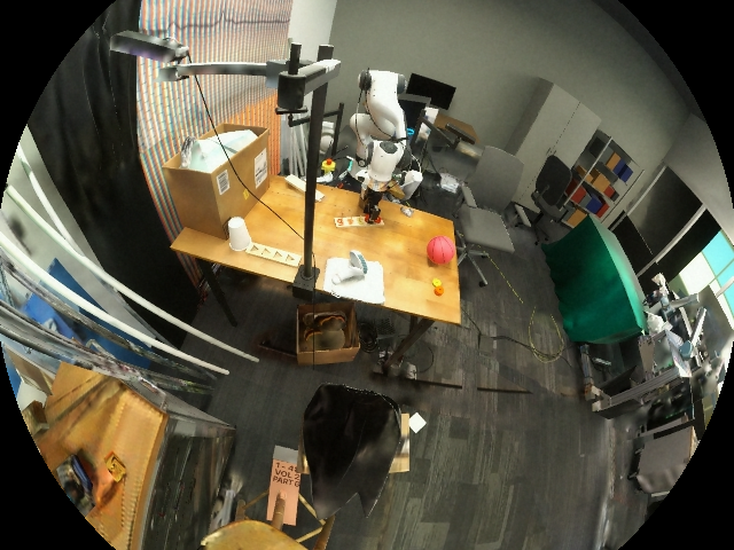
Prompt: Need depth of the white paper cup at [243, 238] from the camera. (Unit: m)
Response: That's 0.87 meters.

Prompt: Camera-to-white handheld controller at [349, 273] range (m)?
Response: The white handheld controller at [349, 273] sits about 0.89 meters away.

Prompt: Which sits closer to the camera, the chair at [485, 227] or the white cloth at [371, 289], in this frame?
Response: It's the white cloth.

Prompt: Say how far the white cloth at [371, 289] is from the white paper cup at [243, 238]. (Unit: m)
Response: The distance is about 0.51 meters.

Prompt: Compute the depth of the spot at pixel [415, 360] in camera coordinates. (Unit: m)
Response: Its depth is about 1.68 meters.

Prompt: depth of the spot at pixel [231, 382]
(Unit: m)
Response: The depth is 1.33 meters.

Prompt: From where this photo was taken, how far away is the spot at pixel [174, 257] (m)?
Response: Looks like 1.16 meters.

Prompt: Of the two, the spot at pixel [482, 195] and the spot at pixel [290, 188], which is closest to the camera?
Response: The spot at pixel [290, 188] is closer.

